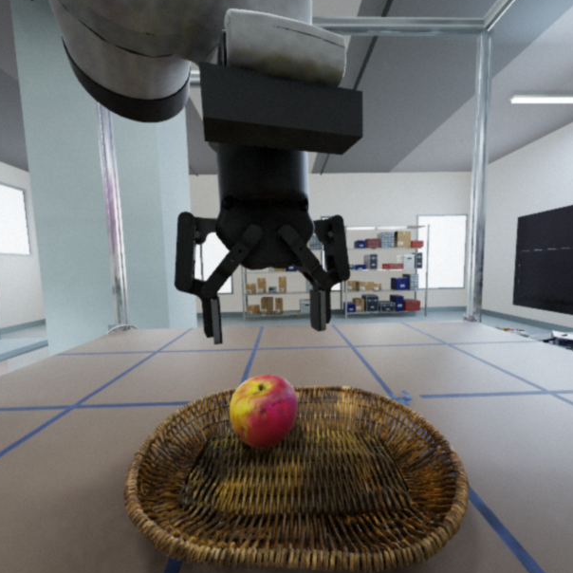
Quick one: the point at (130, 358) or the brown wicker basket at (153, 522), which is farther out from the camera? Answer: The point at (130, 358).
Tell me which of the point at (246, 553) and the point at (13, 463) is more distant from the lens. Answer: The point at (13, 463).
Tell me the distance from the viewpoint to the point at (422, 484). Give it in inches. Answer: 7.8 inches.
